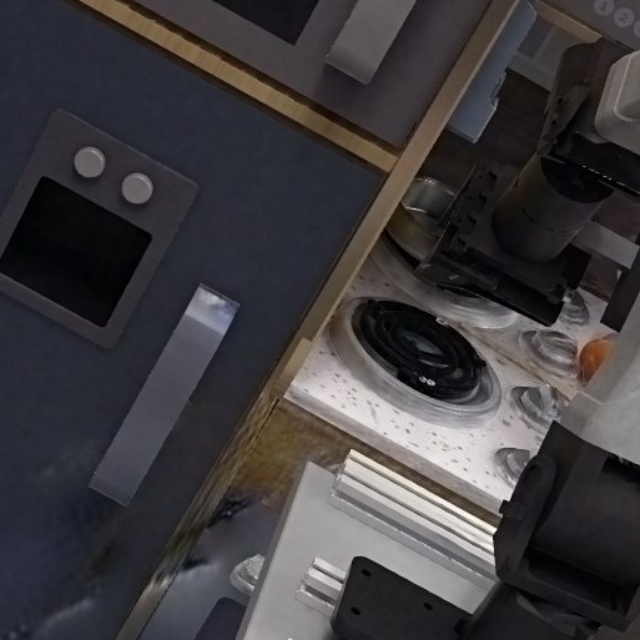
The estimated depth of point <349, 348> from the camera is 1.5 metres.
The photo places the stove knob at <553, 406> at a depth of 1.6 metres.
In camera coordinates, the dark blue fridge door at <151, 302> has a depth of 1.5 metres.
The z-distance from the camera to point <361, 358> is 1.5 metres.
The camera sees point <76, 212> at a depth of 1.5 metres.
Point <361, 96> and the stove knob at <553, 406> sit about 0.3 metres from each other.
